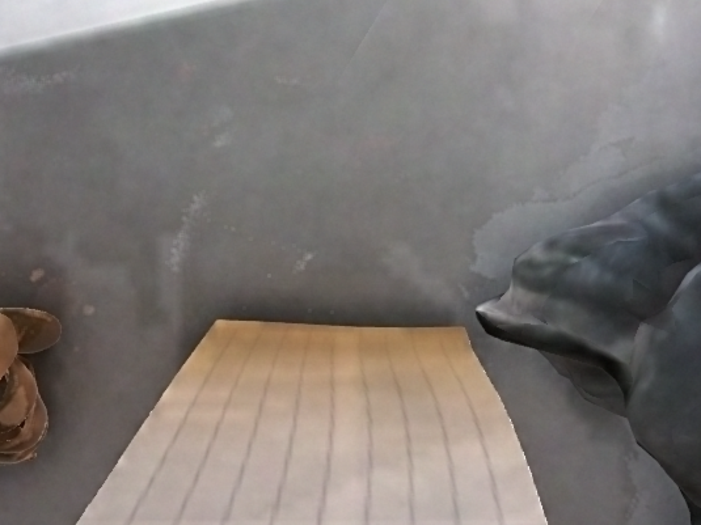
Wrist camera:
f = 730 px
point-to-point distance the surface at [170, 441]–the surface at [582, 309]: 9.2 cm.
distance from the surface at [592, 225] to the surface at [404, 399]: 6.1 cm.
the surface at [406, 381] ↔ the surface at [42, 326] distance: 9.9 cm.
